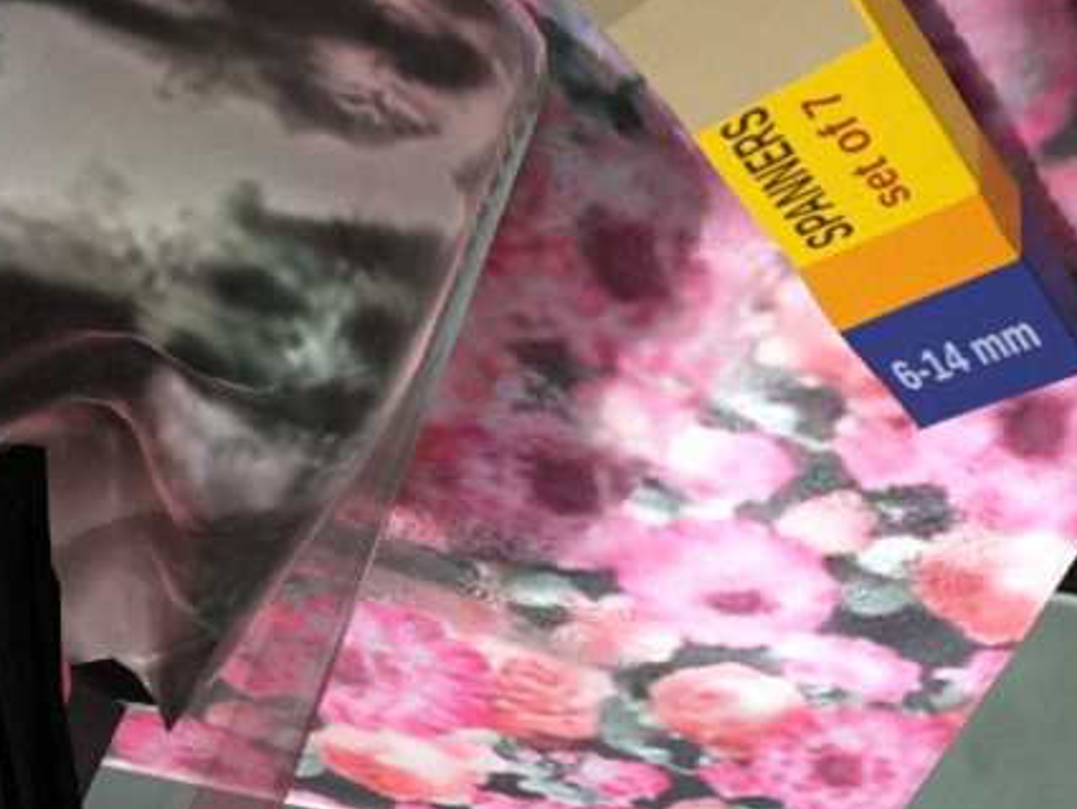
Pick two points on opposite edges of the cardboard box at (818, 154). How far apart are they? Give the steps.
True span ≈ 3.9 cm
Edges: (742, 201), (947, 76)
Span in pixels = sqrt((947 - 742)^2 + (201 - 76)^2) = 240 px
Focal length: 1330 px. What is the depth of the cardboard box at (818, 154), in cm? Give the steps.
Distance = focal length * true span / span in pixels = 1330 * 3.9 / 240 = 21.6 cm
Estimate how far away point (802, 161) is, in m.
0.219
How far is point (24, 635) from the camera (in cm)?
7.4
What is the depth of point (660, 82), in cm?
21.1
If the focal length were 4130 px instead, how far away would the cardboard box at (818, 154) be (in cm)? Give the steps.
Distance = focal length * true span / span in pixels = 4130 * 3.9 / 240 = 67.1 cm
